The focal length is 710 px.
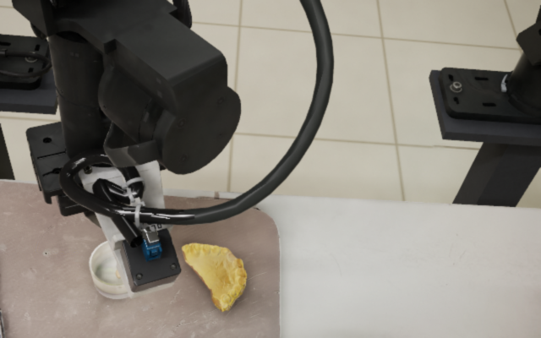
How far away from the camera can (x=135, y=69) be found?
1.219 ft

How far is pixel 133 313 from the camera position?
0.576 m

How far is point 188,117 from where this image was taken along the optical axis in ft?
1.219

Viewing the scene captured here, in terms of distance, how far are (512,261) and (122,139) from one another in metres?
0.400

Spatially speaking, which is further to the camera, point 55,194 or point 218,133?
point 55,194

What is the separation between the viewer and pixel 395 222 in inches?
26.25

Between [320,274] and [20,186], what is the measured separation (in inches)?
11.09

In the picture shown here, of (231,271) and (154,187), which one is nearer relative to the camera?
(154,187)

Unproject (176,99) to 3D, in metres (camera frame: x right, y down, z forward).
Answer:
(-0.047, -0.035, 0.355)

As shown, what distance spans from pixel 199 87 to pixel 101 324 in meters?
0.280

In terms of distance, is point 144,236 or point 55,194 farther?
point 55,194

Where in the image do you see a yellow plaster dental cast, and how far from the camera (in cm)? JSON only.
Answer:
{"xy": [224, 269], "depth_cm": 60.0}

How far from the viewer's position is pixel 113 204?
0.422 m

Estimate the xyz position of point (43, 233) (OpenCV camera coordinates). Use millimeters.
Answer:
(-196, 56, 614)

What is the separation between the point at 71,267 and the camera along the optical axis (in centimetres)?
59.6

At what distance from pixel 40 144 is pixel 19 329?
16.5cm

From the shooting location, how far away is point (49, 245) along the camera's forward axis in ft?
1.993

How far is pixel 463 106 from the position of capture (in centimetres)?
74.7
